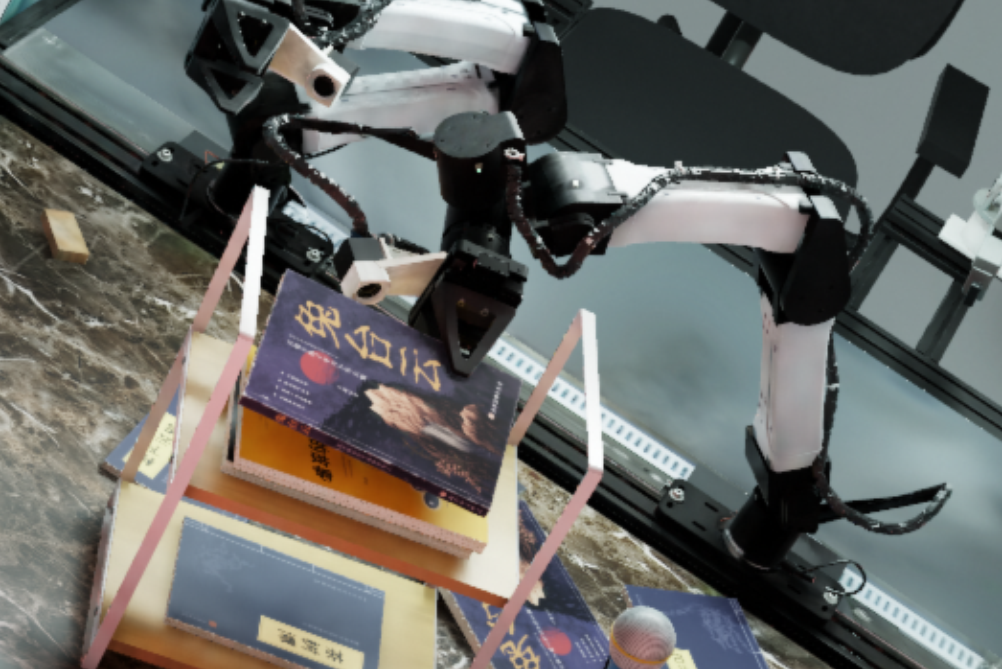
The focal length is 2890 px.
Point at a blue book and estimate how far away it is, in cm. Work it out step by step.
Position in the image: (253, 616)
Edges: (172, 569), (381, 645)
Apparent size = sqrt((381 - 172)^2 + (645 - 569)^2) = 222 px
True size: about 18.6 cm
Depth = focal length * true size / apparent size = 2890 * 18.6 / 222 = 242.1 cm
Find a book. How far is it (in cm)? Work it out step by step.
Position in the image: (351, 395)
Edges: (260, 335), (505, 449)
Apparent size = sqrt((505 - 260)^2 + (449 - 335)^2) = 270 px
True size: about 21.1 cm
Depth = focal length * true size / apparent size = 2890 * 21.1 / 270 = 225.8 cm
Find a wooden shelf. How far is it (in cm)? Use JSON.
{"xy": [142, 562], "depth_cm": 222.2}
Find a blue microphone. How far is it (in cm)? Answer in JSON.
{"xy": [656, 635], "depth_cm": 223.0}
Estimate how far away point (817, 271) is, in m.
2.50
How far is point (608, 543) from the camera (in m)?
2.74
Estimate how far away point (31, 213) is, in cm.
271.5
